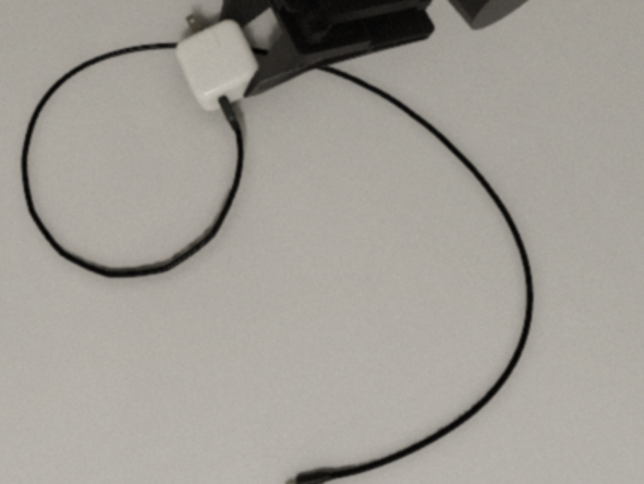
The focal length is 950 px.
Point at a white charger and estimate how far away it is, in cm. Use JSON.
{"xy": [216, 69], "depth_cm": 59.7}
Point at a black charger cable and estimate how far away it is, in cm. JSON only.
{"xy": [301, 480], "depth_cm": 53.6}
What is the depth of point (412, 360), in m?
0.567
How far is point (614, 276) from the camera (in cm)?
58.3
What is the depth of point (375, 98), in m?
0.633
